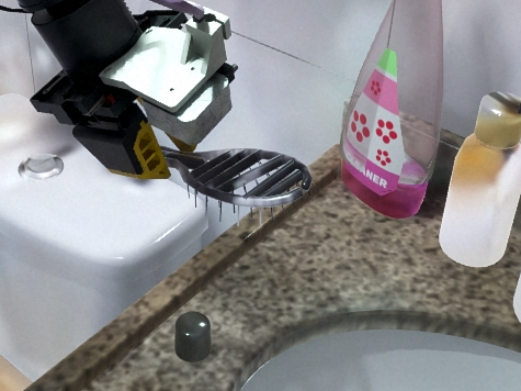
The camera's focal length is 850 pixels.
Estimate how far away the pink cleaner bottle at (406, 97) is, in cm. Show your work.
True span ≈ 6.9 cm
Endpoints: (354, 87), (443, 105)
Span in the image = sqrt((443 - 354)^2 + (105 - 87)^2) = 91 px
Distance from the camera = focal length * true span / span in the image = 850 * 6.9 / 91 = 64.5 cm
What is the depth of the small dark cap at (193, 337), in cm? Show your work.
True span ≈ 3.3 cm
Endpoints: (193, 311), (193, 362)
Span in the image = 362 - 311 = 51 px
Distance from the camera = focal length * true span / span in the image = 850 * 3.3 / 51 = 55.0 cm
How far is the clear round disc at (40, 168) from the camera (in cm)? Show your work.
True span ≈ 5.3 cm
Endpoints: (17, 168), (63, 168)
Span in the image = 63 - 17 = 46 px
Distance from the camera = focal length * true span / span in the image = 850 * 5.3 / 46 = 97.9 cm
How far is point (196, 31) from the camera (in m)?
0.501
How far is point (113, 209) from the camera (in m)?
0.943
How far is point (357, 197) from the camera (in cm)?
71.4
